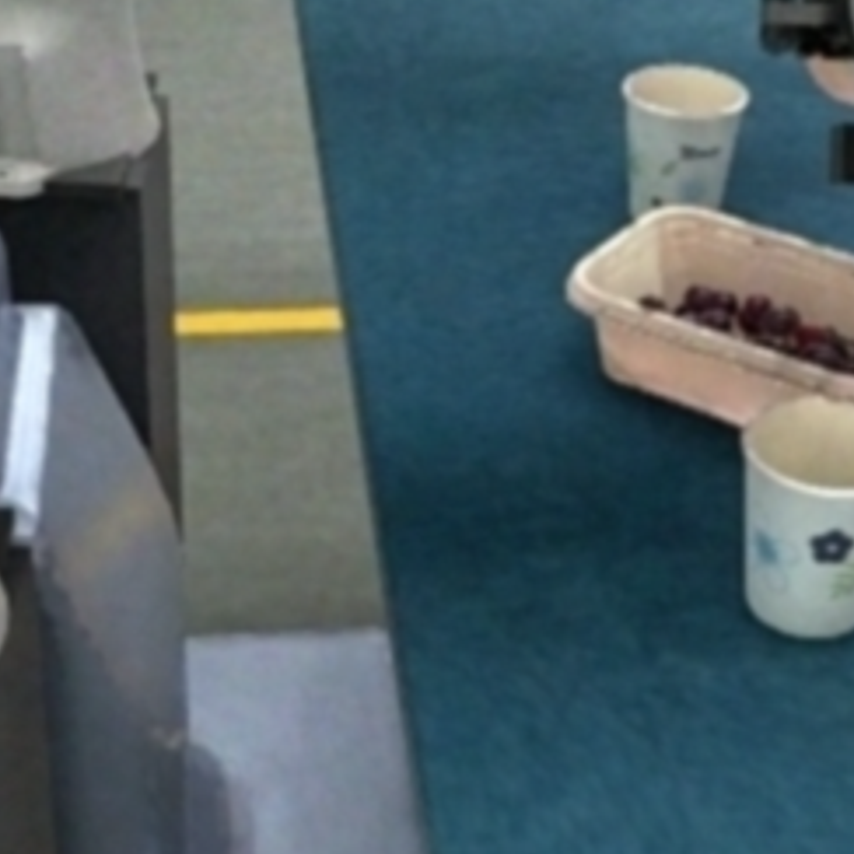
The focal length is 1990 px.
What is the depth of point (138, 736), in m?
1.033
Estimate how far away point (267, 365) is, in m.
2.453
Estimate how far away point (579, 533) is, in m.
0.912
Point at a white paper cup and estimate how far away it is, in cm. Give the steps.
Pixel: (834, 551)
Endpoints: (829, 399), (829, 636)
Size in pixels = 636 - 399 = 237 px
True size: about 10.2 cm
Distance = focal length * true size / size in pixels = 1990 * 10.2 / 237 = 85.6 cm
